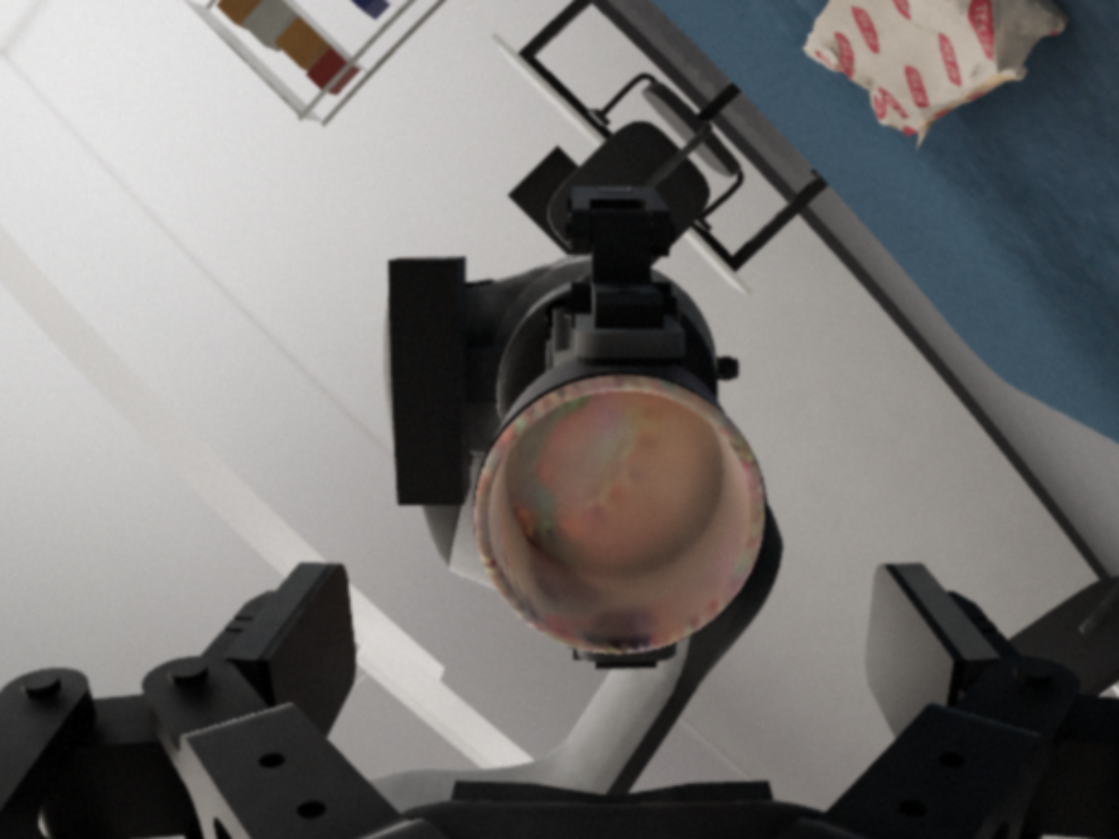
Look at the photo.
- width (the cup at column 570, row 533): 2.3 in
